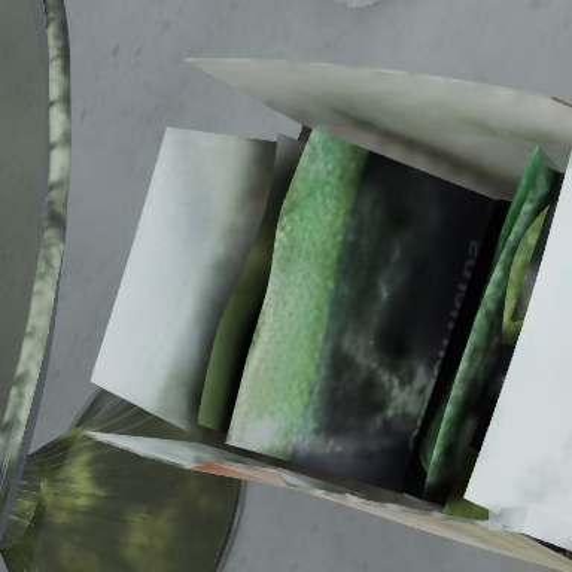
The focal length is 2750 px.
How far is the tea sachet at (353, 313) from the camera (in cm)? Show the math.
Actual size ≈ 6.2 cm
Edges: (305, 466), (402, 163)
Size in pixels = √((402 − 305)² + (466 − 163)²) = 318 px
Distance = focal length × actual size / size in pixels = 2750 × 6.2 / 318 = 53.6 cm
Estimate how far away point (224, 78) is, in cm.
54.1
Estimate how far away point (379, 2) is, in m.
0.758
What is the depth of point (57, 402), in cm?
84.0
